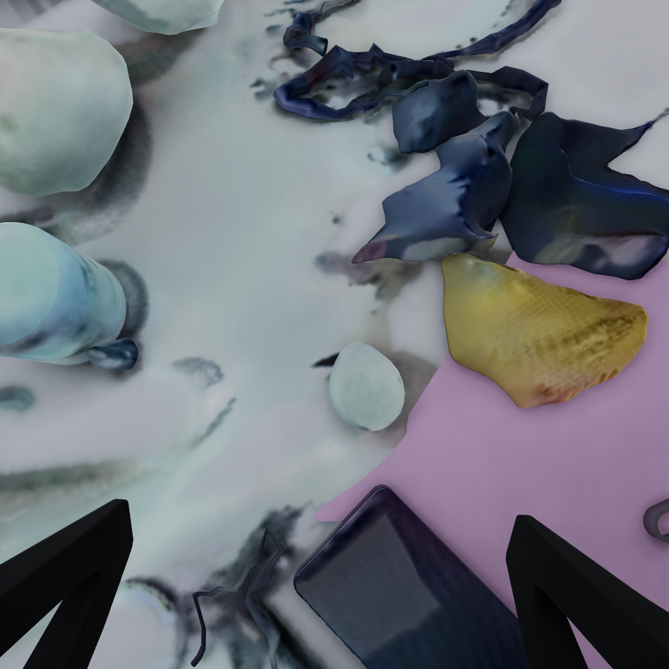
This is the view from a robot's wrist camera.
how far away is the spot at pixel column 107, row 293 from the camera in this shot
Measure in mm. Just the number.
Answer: 278
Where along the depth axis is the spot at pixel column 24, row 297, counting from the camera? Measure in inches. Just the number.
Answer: 9.1
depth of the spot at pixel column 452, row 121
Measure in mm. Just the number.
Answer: 315
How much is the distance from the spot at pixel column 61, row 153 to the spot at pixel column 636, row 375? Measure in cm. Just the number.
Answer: 37.9
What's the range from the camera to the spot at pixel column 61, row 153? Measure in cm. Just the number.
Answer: 26.5
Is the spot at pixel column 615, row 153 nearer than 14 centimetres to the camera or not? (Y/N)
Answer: N
